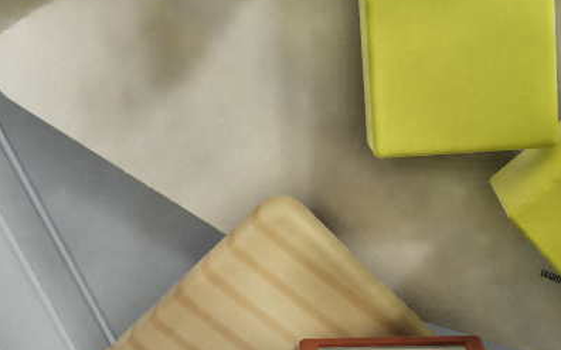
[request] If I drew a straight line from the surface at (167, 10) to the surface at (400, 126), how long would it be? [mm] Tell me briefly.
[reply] Around 43 mm, point to point.
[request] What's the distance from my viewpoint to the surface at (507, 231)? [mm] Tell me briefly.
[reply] I'd say 184 mm.
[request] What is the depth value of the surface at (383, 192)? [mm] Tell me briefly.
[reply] 183 mm.
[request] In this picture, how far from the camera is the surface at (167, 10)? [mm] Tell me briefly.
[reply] Roughly 176 mm.
